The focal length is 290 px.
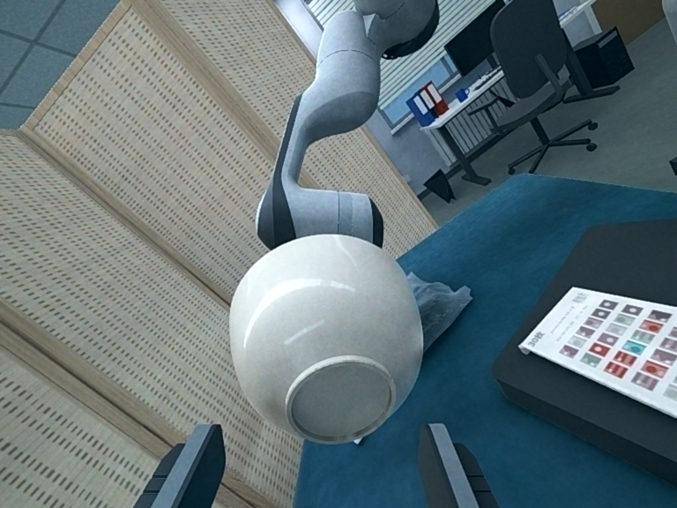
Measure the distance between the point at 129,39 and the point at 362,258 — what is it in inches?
39.01

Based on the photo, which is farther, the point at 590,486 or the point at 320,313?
the point at 590,486

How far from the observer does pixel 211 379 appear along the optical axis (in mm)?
798

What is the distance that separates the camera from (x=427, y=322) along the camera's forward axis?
504 millimetres

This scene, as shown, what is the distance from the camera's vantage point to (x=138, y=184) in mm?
887

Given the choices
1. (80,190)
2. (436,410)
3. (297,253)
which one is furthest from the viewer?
(80,190)

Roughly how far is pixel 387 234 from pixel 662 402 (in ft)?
2.825

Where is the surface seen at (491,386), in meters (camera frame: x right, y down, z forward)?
(0.198, 0.172, 0.379)

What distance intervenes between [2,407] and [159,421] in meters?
0.244

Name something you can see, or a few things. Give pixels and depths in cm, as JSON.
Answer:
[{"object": "cream bowl", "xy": [293, 334], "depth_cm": 12.5}, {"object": "white box", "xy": [614, 341], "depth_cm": 27.1}]

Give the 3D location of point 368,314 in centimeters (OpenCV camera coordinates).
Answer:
(1.3, 2.7, 12.9)

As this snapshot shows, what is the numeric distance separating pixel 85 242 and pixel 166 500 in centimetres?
92.1

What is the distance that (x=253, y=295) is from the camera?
14.5 centimetres

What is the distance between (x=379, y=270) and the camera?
0.150m

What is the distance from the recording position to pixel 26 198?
0.705m

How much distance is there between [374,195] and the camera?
108.6 cm

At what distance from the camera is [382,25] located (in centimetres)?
47.2

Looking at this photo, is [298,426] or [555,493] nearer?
[298,426]
